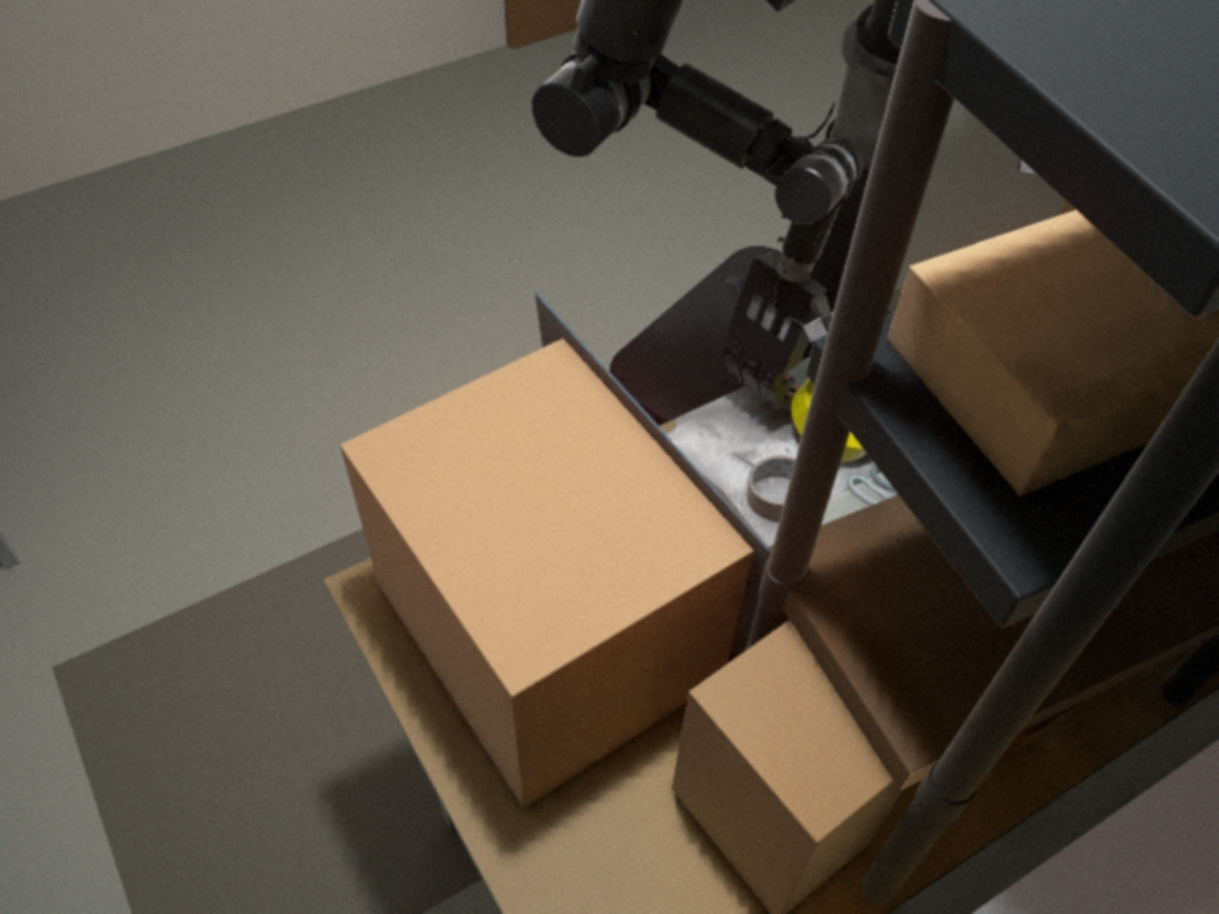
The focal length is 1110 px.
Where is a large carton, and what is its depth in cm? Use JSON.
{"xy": [602, 549], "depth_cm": 116.8}
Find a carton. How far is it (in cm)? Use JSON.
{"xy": [783, 775], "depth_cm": 106.0}
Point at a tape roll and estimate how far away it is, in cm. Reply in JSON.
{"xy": [757, 470], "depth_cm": 156.7}
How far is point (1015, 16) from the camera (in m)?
0.633
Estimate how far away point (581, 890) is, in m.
1.248
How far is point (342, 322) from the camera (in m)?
2.797
